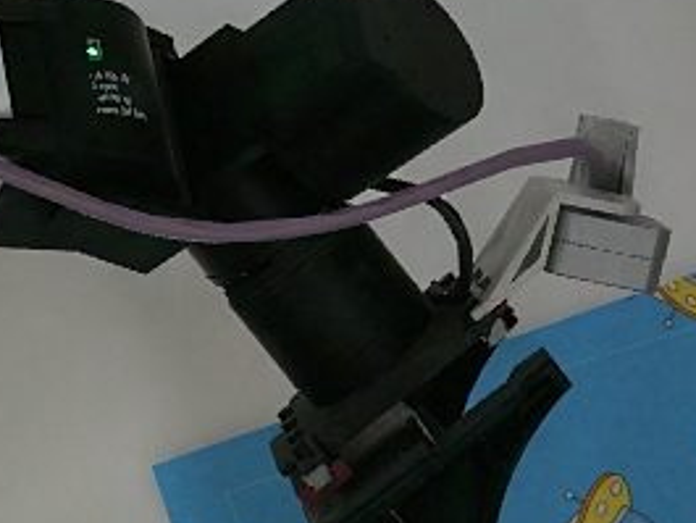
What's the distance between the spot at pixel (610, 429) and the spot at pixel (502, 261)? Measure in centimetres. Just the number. 22.7
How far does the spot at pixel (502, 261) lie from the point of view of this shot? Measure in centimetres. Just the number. 93.4
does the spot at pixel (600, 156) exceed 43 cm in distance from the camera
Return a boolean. true
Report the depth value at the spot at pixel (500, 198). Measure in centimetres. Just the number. 120.3
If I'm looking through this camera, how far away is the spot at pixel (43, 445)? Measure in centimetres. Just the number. 117.5
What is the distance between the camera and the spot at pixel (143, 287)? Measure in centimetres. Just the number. 120.6
